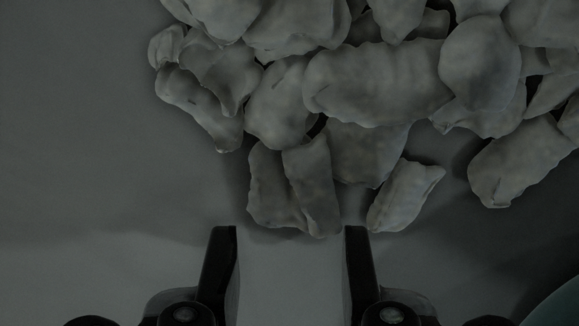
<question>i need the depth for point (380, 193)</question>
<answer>Estimated at 0.187 m.</answer>
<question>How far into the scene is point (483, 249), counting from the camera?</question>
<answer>Depth: 0.207 m.</answer>
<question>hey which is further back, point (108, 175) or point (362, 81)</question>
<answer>Farther: point (108, 175)</answer>
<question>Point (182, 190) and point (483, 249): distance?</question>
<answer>Approximately 0.094 m.</answer>
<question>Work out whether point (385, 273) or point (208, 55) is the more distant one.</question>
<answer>The farther one is point (385, 273).</answer>
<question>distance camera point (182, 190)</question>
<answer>It's roughly 0.191 m from the lens.</answer>
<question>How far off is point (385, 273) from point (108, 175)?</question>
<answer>Just about 0.091 m.</answer>
